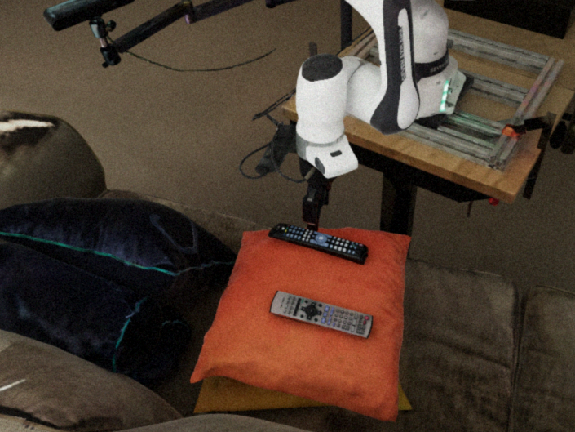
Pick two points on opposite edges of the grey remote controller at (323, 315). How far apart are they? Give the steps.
True span: about 19.6 cm
Edge pixels: (271, 301), (371, 328)
Span in the image = sqrt((371 - 271)^2 + (328 - 301)^2) = 104 px
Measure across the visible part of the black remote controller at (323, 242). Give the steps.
True span: about 21.3 cm
Edge pixels: (272, 227), (367, 256)
Span in the image = sqrt((367 - 272)^2 + (256 - 227)^2) = 99 px
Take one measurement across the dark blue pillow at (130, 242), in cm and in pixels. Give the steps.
True span: about 44.4 cm
Edge pixels: (31, 201), (224, 281)
Span in the image = sqrt((224 - 31)^2 + (281 - 201)^2) = 209 px
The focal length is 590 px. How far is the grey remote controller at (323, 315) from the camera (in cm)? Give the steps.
Distance = focal length * true span / span in the image = 590 * 19.6 / 104 = 111.2 cm
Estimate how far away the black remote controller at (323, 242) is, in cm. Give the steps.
Distance = focal length * true span / span in the image = 590 * 21.3 / 99 = 126.9 cm
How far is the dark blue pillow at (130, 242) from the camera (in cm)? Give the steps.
Distance = focal length * true span / span in the image = 590 * 44.4 / 209 = 125.3 cm
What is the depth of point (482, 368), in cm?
128.4
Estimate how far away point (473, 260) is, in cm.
208.6
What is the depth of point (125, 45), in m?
1.23
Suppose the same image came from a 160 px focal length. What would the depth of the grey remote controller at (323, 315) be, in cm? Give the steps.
Distance = focal length * true span / span in the image = 160 * 19.6 / 104 = 30.2 cm
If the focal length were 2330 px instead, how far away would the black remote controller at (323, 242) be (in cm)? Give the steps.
Distance = focal length * true span / span in the image = 2330 * 21.3 / 99 = 501.3 cm
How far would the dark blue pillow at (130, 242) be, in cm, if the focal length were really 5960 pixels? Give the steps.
Distance = focal length * true span / span in the image = 5960 * 44.4 / 209 = 1266.1 cm
